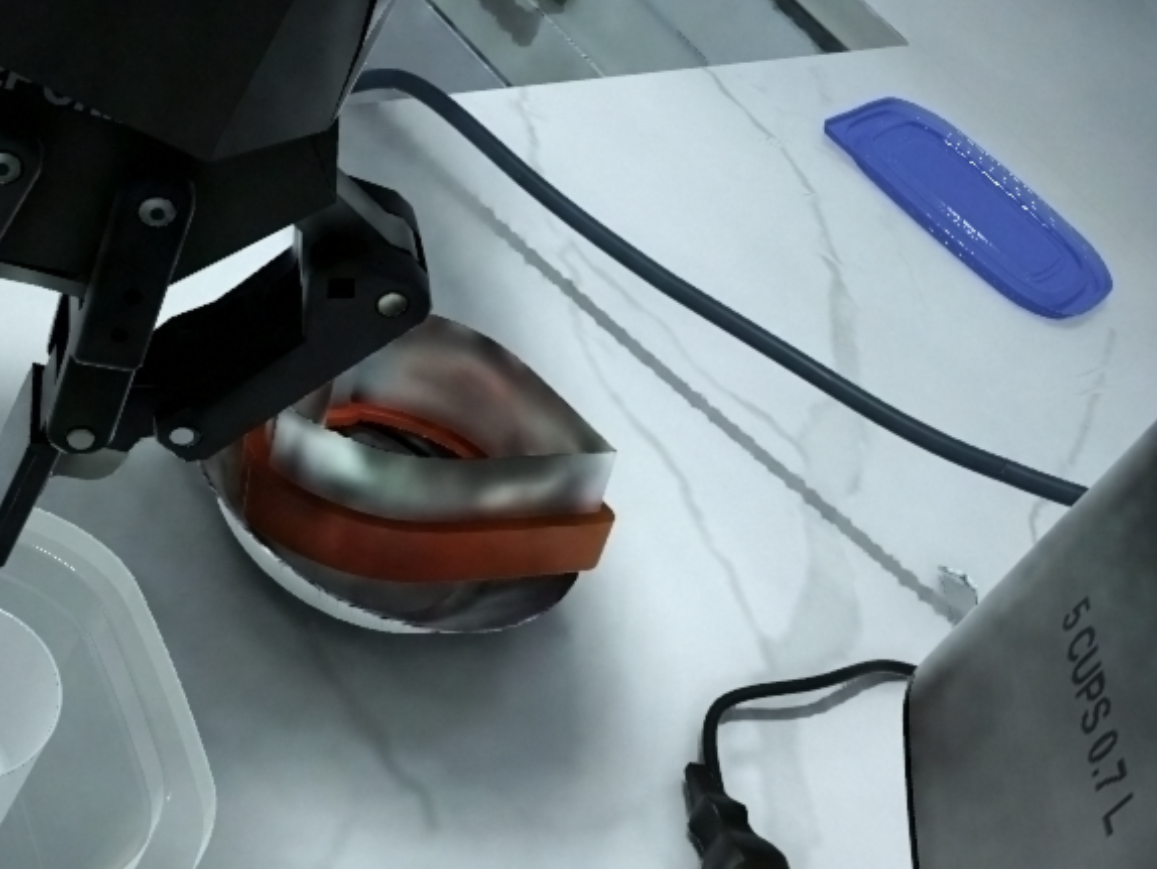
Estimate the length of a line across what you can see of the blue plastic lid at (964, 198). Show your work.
True size ≈ 16.4 cm
Edges: (857, 106), (1092, 308)
Size in pixels = sqrt((1092 - 857)^2 + (308 - 106)^2) = 310 px
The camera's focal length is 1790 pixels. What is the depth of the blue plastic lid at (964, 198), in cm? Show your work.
Distance = focal length * true size / size in pixels = 1790 * 16.4 / 310 = 94.7 cm
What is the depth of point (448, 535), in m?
0.510
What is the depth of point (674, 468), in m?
0.663
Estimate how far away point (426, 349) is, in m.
0.577
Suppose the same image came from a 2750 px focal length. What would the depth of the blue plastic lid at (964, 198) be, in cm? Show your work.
Distance = focal length * true size / size in pixels = 2750 * 16.4 / 310 = 145.5 cm
